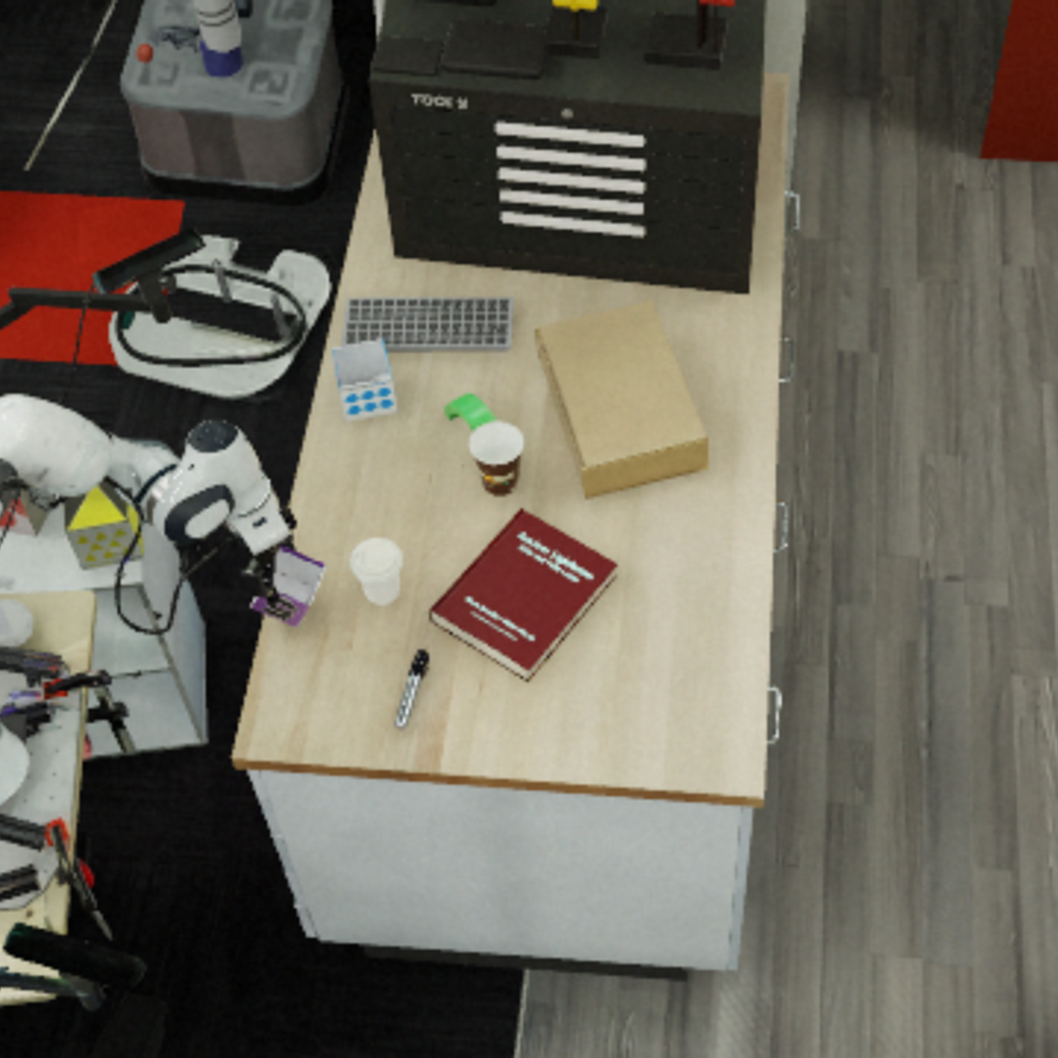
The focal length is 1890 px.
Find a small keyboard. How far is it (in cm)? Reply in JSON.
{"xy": [492, 315], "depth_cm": 336.2}
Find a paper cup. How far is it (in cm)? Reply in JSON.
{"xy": [486, 445], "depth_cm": 314.6}
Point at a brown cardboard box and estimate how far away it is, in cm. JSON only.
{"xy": [659, 439], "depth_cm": 311.2}
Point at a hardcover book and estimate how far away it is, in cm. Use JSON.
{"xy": [495, 598], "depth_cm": 299.8}
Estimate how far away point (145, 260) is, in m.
2.819
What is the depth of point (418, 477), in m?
3.188
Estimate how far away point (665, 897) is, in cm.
323.2
